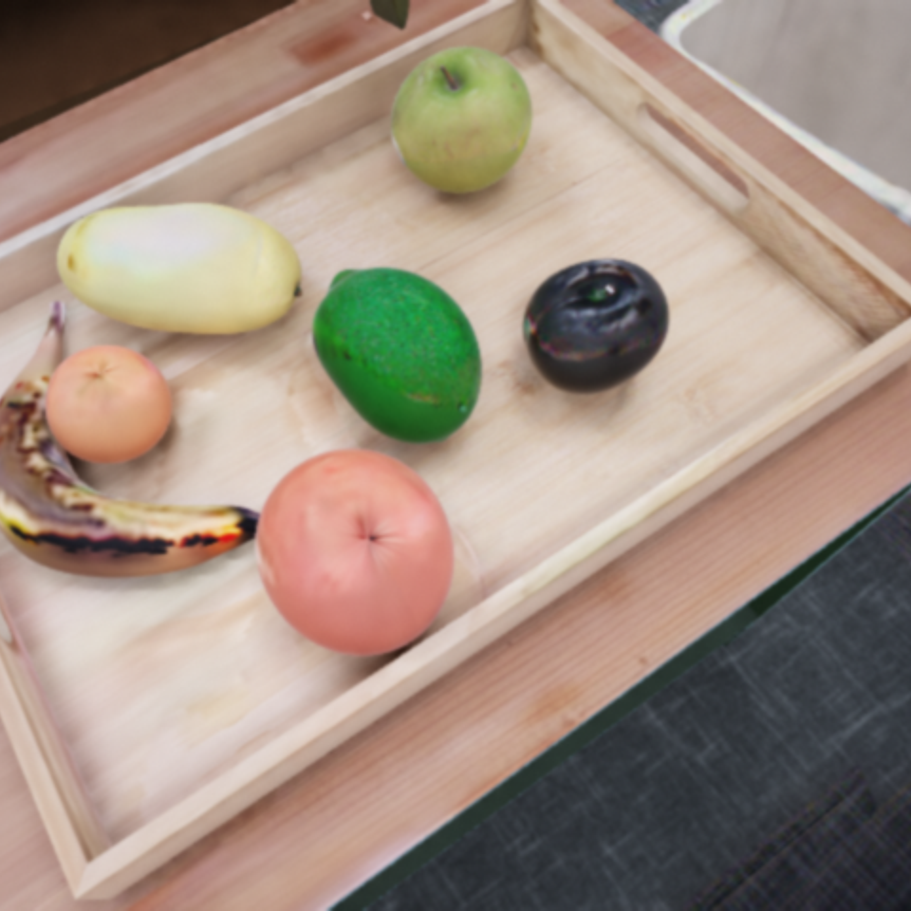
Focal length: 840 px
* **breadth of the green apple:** 6.8 centimetres
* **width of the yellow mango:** 5.8 centimetres
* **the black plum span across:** 6.1 centimetres
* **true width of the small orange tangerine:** 5.4 centimetres
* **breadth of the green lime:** 8.3 centimetres
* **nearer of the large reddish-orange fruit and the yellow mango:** the large reddish-orange fruit
